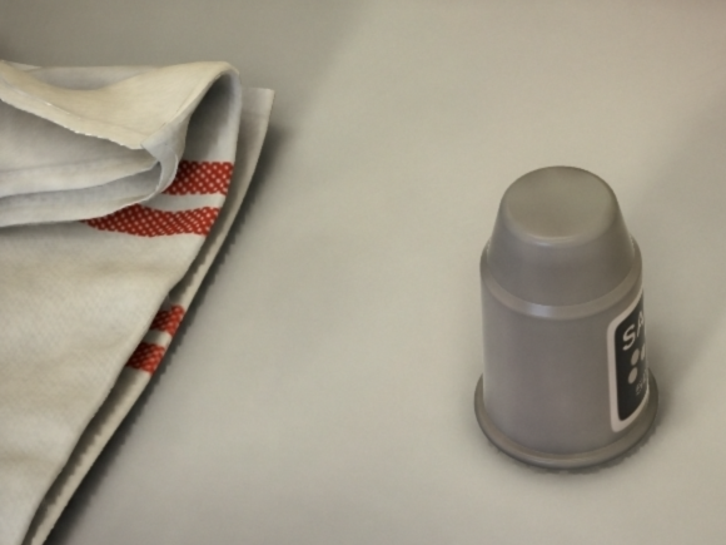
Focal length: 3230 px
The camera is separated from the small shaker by 78.9 centimeters.
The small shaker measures 4.0 centimeters across.
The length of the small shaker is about 7.8 centimeters.
